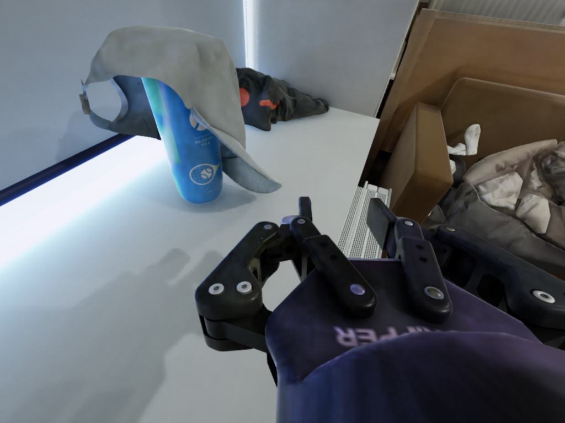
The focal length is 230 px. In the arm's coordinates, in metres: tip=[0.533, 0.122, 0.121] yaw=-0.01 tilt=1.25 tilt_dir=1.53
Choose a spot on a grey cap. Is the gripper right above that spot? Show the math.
Grey cap: pixel (195, 71)
Going straight down, the gripper lands at: (306, 294)
Error right in the picture ≈ -0.136 m
Error up in the picture ≈ 0.125 m
Picture right, in the arm's axes = (cos(yaw), sin(yaw)) = (cos(-0.01), sin(-0.01)) = (1.000, -0.010)
Picture up, in the arm's axes = (-sin(yaw), cos(yaw)) = (0.010, 1.000)
Move = error right × picture right + error up × picture up = -0.136 × (1.000, -0.010) + 0.125 × (0.010, 1.000) = (-0.135, 0.126) m
New position = tip + move = (0.533, 0.122) + (-0.135, 0.126) = (0.398, 0.248) m
Length of the move = √((-0.135)² + 0.126²) = 0.185 m
Lined up (within 0.02 m)? 0.185 ≥ 0.02, so no
